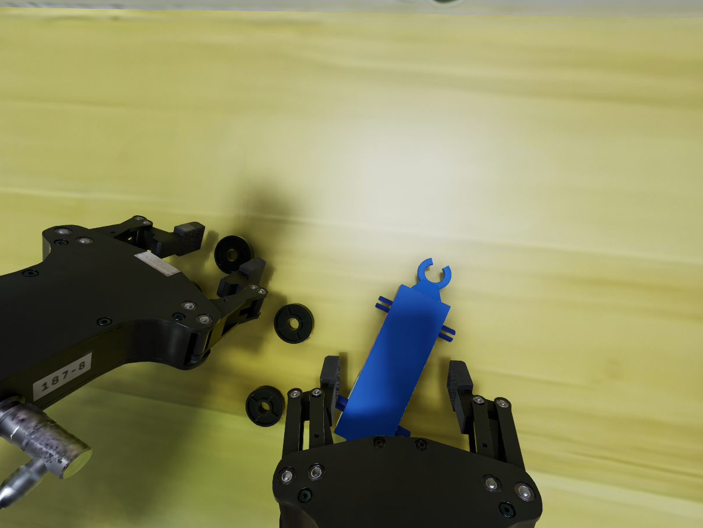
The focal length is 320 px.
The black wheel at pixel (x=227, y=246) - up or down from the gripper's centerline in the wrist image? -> Up
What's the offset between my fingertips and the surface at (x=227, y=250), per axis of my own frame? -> Left 0.113 metres, up 0.046 metres, forward 0.062 metres
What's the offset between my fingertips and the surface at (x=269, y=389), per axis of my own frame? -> Left 0.082 metres, down 0.041 metres, forward 0.025 metres
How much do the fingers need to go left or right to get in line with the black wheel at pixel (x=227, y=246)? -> Left 0.114 metres
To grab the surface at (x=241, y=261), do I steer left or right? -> Left
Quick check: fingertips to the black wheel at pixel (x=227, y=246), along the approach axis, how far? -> 0.063 metres
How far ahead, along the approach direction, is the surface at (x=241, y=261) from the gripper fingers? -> 0.060 metres
